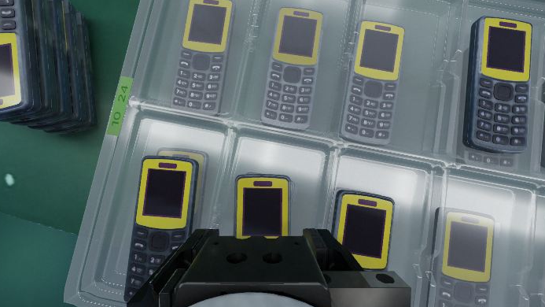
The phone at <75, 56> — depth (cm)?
19.1 centimetres
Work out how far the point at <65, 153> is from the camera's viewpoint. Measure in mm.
204 millimetres
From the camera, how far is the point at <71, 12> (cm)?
19.7 centimetres
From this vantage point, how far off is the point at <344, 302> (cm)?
6.3 centimetres
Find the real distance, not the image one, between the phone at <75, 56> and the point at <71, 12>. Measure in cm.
4.5 centimetres
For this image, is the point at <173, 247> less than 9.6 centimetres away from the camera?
Nope
